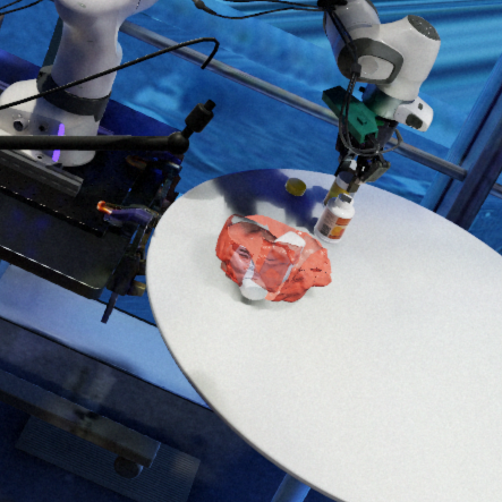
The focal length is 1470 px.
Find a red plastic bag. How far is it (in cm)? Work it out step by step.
Position in the image: (258, 240)
Edges: (218, 238), (329, 283)
Apparent size = sqrt((329 - 218)^2 + (283 - 238)^2) = 120 px
Actual size: about 21.7 cm
Depth = focal length * actual size / apparent size = 1470 * 21.7 / 120 = 265.8 cm
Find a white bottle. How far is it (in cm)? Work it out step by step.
Position in the image: (333, 220)
Edges: (323, 241), (348, 194)
Apparent size = sqrt((348 - 323)^2 + (241 - 194)^2) = 53 px
Actual size: about 10.0 cm
Depth = focal length * actual size / apparent size = 1470 * 10.0 / 53 = 277.4 cm
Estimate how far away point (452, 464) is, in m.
2.422
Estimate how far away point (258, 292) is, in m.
2.543
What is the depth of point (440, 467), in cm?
240.4
